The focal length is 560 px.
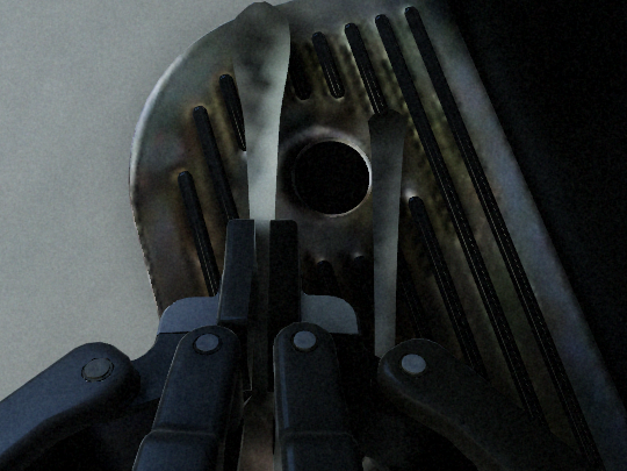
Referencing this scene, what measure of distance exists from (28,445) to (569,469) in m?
0.082

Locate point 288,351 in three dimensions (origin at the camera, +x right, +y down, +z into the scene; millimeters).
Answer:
(-5, 20, 105)

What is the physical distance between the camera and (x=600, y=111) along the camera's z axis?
0.418 feet

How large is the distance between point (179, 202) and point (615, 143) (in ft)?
0.378

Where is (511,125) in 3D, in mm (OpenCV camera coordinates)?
(59, -34, 169)

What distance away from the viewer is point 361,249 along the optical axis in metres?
0.167

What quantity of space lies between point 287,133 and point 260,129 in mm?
18

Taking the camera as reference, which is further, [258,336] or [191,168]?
[191,168]

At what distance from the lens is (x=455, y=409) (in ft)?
0.317

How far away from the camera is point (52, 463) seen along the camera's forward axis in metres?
0.106

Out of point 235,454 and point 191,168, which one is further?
point 191,168

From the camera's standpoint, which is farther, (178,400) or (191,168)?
(191,168)

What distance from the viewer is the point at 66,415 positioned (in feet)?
0.307

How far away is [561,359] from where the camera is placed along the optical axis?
6.56 inches

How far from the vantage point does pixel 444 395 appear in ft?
0.324

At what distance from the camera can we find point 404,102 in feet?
0.568
